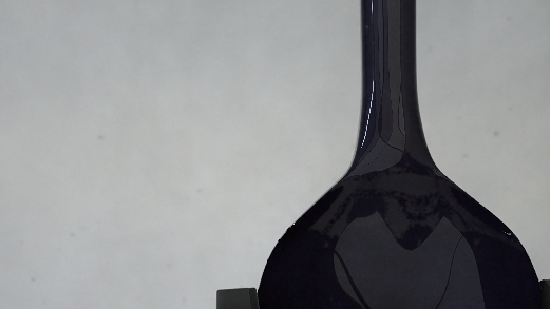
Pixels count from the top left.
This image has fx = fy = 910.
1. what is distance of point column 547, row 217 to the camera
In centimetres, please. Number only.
30.9
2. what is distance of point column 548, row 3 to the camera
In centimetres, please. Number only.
27.2
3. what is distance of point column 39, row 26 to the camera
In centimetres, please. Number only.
26.2
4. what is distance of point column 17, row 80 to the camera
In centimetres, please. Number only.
26.9
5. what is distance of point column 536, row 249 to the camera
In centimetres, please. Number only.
31.6
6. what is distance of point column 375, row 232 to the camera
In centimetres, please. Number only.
17.0
